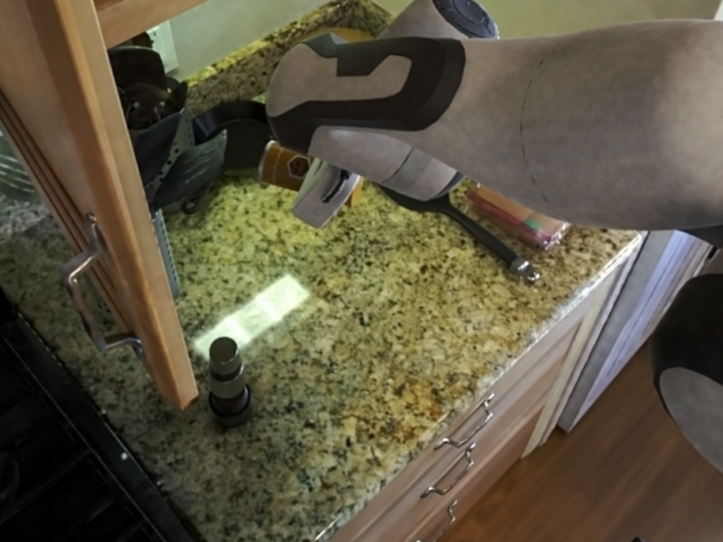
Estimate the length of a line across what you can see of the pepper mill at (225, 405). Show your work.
True span ≈ 5.6 cm
Edge pixels: (208, 409), (253, 399)
Apparent span = √((253 − 208)² + (409 − 399)²) = 46 px
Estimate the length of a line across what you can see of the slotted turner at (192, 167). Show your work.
True span ≈ 11.4 cm
Edge pixels: (153, 198), (226, 142)
Apparent span = √((226 − 153)² + (198 − 142)²) = 92 px
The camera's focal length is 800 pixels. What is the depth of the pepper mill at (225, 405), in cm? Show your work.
Depth = focal length × true span / apparent span = 800 × 5.6 / 46 = 97.4 cm
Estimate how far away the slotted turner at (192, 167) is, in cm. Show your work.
Depth = focal length × true span / apparent span = 800 × 11.4 / 92 = 99.1 cm
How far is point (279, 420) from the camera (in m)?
1.005
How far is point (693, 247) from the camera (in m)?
1.721
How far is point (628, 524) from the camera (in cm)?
182.3
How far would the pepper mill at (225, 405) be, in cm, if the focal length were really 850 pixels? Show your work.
Depth = focal length × true span / apparent span = 850 × 5.6 / 46 = 103.5 cm
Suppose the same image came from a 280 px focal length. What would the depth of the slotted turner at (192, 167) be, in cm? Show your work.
Depth = focal length × true span / apparent span = 280 × 11.4 / 92 = 34.7 cm
